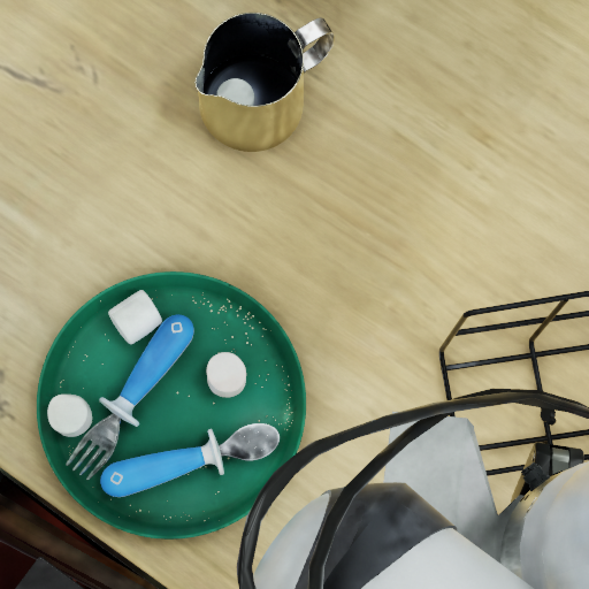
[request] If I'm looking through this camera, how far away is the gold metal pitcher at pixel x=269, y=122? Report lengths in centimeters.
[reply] About 97.0 cm from the camera.
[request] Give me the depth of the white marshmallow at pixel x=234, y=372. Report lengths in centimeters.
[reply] Its depth is about 94.8 cm.
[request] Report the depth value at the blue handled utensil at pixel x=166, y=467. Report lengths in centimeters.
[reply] Close to 94.1 cm.
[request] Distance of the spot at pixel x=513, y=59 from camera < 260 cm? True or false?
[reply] True.
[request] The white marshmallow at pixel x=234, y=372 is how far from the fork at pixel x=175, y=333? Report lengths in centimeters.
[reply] Estimated: 5.1 cm.
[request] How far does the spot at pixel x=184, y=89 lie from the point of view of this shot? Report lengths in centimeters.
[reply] 102.7 cm from the camera.
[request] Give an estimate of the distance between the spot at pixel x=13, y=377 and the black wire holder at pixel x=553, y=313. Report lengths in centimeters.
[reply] Around 37.8 cm, point to point.
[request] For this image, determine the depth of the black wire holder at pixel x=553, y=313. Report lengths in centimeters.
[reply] It's about 92.1 cm away.
